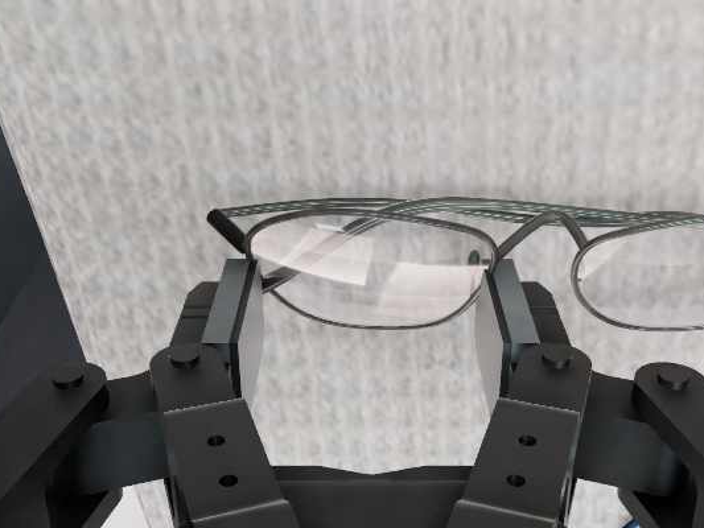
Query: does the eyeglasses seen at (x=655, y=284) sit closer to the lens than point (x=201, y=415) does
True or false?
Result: false
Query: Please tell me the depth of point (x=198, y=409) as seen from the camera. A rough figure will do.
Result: about 0.14 meters
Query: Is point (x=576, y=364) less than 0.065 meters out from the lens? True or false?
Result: false
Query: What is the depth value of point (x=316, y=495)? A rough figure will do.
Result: about 0.13 meters
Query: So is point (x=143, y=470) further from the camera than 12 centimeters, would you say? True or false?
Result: true
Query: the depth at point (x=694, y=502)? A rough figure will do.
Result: about 0.16 meters
